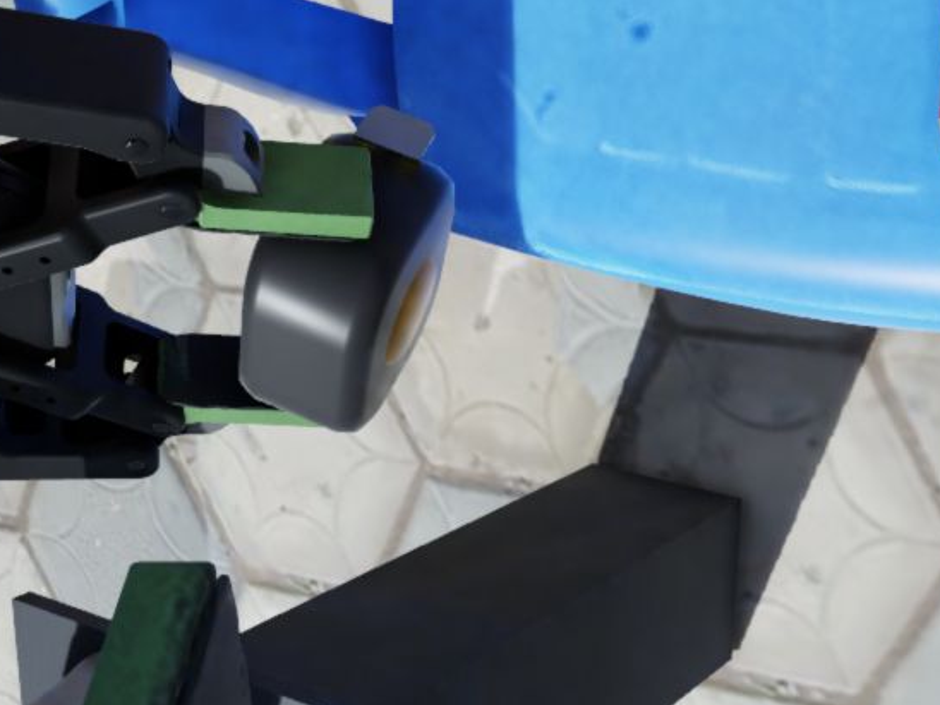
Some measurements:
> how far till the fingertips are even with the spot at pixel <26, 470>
19.9cm
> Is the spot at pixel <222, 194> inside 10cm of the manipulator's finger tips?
no
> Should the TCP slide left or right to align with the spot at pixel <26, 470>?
left
